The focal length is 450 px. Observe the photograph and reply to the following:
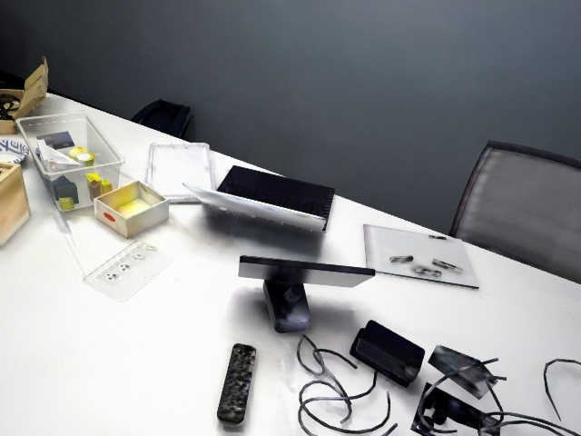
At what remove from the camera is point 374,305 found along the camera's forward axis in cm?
103.2

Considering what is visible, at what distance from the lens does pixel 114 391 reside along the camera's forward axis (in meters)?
0.763

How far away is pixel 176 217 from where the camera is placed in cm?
118.4

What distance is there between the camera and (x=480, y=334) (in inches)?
39.76

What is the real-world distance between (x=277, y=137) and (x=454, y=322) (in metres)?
1.867

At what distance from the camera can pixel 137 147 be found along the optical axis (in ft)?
4.769

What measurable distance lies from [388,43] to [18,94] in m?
1.604

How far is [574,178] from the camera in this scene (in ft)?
4.024

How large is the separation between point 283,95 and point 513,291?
68.97 inches

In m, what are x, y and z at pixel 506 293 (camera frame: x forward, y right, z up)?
(1.143, 0.552, -0.194)

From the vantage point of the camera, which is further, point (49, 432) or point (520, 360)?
point (520, 360)

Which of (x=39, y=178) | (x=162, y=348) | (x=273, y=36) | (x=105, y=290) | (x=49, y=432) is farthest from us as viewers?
(x=273, y=36)

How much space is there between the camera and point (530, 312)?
1.098 m

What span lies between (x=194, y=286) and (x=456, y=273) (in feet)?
2.186

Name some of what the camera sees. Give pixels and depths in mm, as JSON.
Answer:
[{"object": "light grey board", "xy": [425, 248], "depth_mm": 1235}, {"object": "small wooden box", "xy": [120, 211], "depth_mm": 1158}, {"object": "black rectangular box", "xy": [380, 356], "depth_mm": 844}, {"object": "tablet stand", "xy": [284, 296], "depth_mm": 946}]

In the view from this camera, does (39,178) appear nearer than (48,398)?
No

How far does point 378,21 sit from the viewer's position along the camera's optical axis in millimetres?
2137

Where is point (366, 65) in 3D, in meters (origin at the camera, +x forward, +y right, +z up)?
(2.259, 0.384, 0.770)
